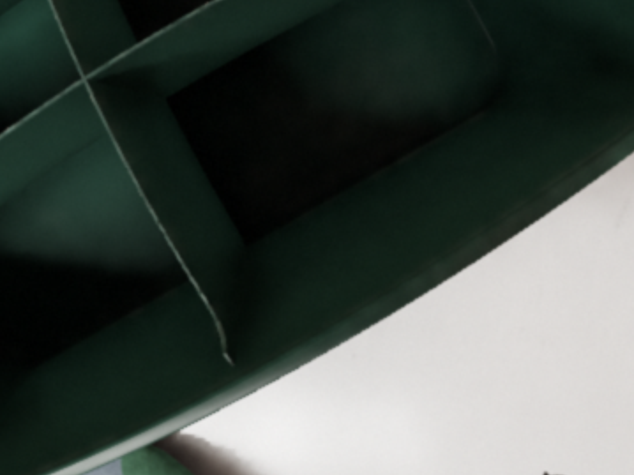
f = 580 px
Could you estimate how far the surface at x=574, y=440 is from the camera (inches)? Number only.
8
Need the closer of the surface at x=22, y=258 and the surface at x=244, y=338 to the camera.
surface at x=244, y=338
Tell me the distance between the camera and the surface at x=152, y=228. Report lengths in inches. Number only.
7
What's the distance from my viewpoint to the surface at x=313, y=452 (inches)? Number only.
8
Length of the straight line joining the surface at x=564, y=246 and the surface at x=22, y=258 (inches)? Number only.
8
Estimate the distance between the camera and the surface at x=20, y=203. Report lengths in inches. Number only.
7
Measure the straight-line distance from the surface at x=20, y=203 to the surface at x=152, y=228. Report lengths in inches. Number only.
2
